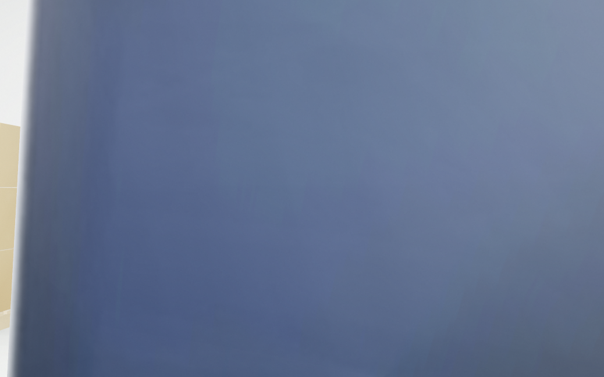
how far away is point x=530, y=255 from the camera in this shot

Approx. 5.9 cm.

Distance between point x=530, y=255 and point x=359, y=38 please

Approx. 2.2 cm.

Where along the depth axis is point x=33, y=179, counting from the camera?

Approx. 6.3 cm.

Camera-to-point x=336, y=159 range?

Approx. 6.1 cm.

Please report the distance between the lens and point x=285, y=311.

Approx. 6.0 cm.

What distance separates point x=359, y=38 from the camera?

Approx. 6.2 cm.

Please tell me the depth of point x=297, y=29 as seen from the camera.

Approx. 6.3 cm.

